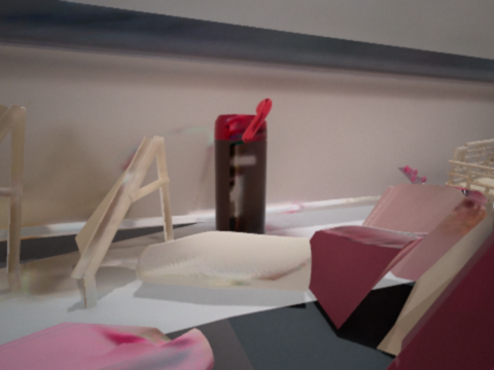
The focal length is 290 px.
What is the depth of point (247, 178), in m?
0.33
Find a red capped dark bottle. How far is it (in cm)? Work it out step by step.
Position in the image: (248, 207)
Edge pixels: (215, 186), (266, 187)
Size in pixels = sqrt((266 - 215)**2 + (187 - 186)**2) = 51 px
Physical size ~ 6.3 cm
Distance = focal length * physical size / size in pixels = 290 * 6.3 / 51 = 35.8 cm
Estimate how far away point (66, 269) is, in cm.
30.6
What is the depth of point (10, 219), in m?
0.25
